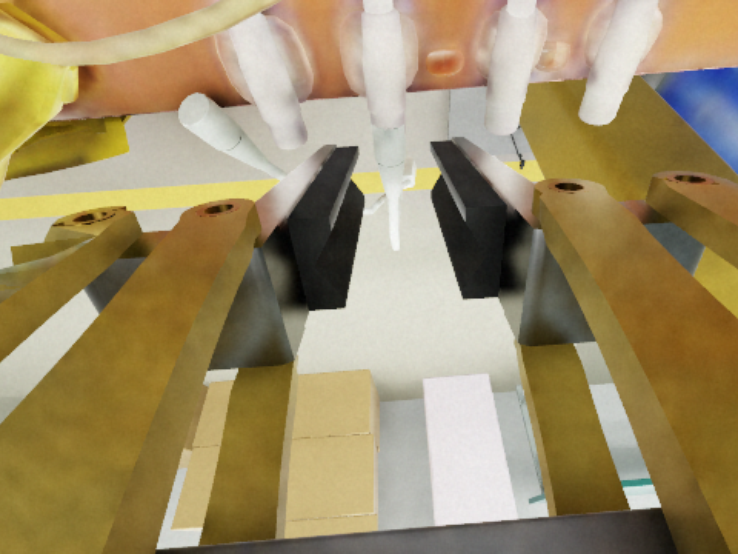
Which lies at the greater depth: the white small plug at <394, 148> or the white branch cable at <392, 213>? the white branch cable
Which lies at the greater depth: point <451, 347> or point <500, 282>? point <451, 347>
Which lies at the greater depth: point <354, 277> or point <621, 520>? point <354, 277>
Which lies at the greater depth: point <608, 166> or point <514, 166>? point <514, 166>
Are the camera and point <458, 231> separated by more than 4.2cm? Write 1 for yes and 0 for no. 1
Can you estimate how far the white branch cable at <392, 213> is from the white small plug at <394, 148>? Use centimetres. 3.8cm
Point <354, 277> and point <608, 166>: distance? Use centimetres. 111.0cm
